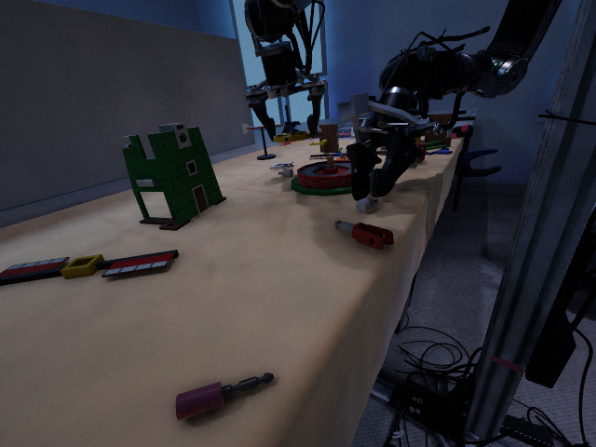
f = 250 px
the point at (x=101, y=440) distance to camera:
13.8 centimeters
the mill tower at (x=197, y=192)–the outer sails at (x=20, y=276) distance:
23.6 centimeters
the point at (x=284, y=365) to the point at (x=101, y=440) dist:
10.6 centimeters
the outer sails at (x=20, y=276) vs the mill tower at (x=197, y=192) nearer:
the outer sails
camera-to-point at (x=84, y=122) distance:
71.4 centimeters
